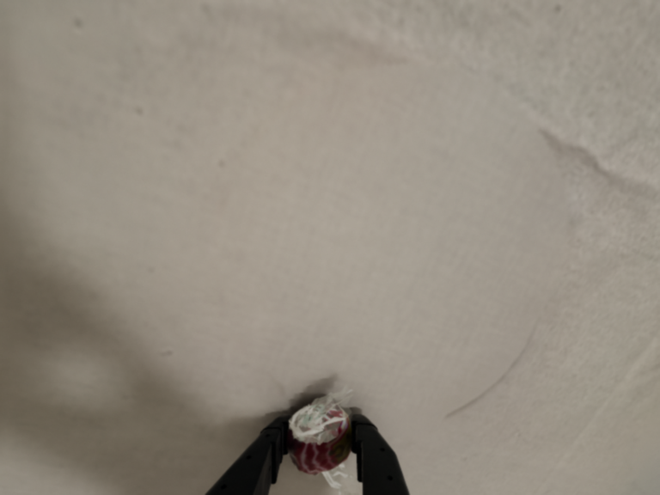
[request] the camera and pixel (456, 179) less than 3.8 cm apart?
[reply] Nope.
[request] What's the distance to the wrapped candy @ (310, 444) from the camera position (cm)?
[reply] About 7.6 cm.
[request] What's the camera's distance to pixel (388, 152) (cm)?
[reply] About 7.4 cm.
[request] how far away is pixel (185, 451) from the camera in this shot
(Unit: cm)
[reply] About 9.5 cm.
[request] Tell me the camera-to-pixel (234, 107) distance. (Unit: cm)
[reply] About 6.7 cm.
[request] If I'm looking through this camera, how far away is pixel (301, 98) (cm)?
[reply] About 6.8 cm.
